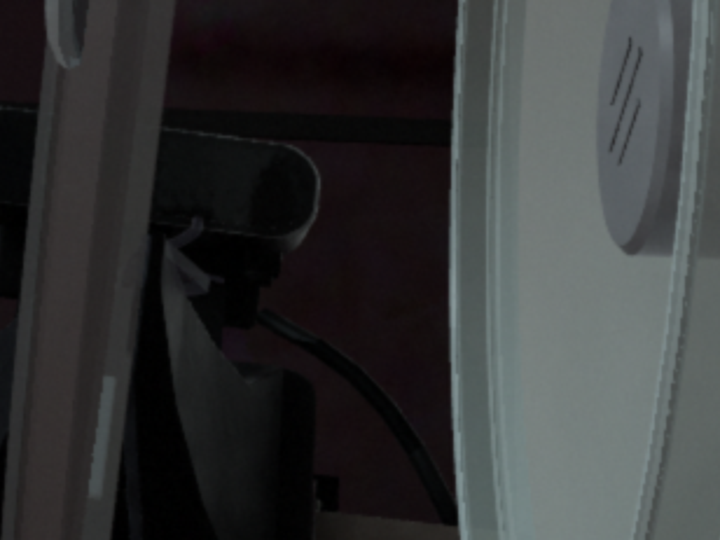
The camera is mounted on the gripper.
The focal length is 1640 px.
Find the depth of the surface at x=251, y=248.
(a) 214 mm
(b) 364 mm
(b)
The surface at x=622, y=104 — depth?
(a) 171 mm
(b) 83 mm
(a)
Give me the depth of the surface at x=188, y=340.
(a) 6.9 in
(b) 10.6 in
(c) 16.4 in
(b)
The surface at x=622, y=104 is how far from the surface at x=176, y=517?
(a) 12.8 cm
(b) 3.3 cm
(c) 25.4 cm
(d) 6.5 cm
(a)
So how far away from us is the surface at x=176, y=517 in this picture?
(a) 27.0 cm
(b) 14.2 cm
(a)
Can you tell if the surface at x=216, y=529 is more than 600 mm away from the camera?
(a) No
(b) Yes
(a)
